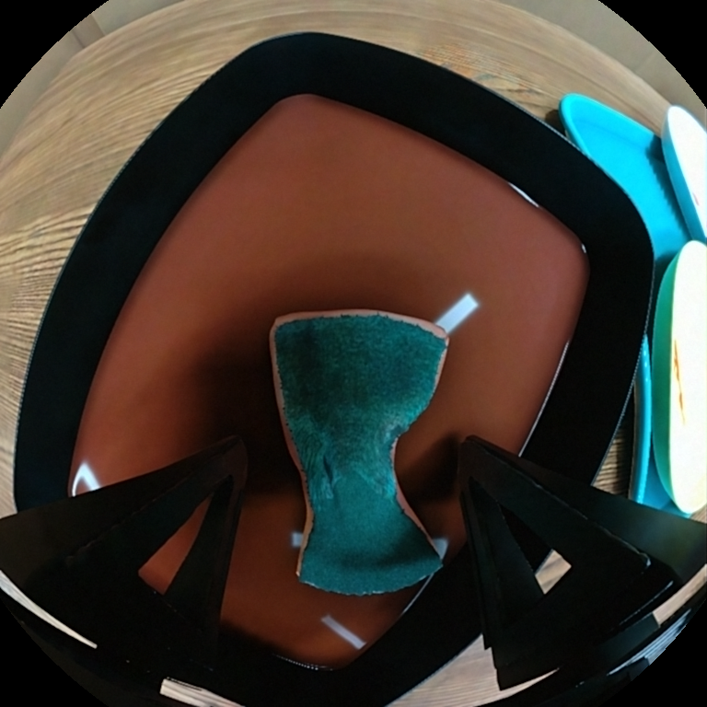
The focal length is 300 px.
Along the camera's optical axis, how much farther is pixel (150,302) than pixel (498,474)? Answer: Approx. 4 centimetres.
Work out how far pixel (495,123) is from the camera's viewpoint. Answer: Approx. 8 centimetres.
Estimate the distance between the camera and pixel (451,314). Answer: Approx. 10 centimetres.
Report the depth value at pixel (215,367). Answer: Approx. 10 centimetres.
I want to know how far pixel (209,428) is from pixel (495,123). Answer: Approx. 16 centimetres.
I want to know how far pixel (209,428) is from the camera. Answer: Approx. 10 centimetres.
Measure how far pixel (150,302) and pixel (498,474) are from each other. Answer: Approx. 13 centimetres.
